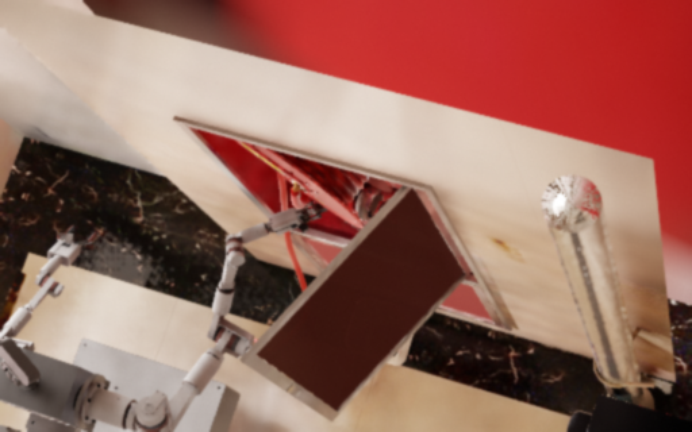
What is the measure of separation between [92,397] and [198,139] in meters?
0.939

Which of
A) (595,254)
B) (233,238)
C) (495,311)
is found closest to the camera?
(595,254)

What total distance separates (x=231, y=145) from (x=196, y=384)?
771mm

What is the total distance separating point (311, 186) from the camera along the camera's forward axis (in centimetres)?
452.1

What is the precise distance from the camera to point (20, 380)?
187.21 inches

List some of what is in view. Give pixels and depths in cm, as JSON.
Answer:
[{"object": "chrome pipe", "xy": [596, 299], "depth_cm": 387.3}, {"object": "red hose", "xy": [287, 234], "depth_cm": 529.0}, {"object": "fire hose cabinet", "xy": [266, 181], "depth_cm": 510.0}]

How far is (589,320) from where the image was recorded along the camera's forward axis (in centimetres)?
413.4

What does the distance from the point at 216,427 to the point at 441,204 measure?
182.6cm

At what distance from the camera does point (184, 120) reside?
169.15 inches

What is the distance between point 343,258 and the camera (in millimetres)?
4175

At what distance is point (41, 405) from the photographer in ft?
16.043

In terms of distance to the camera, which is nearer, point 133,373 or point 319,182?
point 319,182

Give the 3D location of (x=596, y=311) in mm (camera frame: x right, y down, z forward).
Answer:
(594, 226, 4001)

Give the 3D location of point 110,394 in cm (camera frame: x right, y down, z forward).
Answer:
(-68.8, 52.2, 492.3)

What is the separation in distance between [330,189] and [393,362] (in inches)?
64.80

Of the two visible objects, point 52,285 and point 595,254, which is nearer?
point 595,254

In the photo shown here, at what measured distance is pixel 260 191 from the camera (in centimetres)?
506.4

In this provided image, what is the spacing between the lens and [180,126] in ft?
14.267
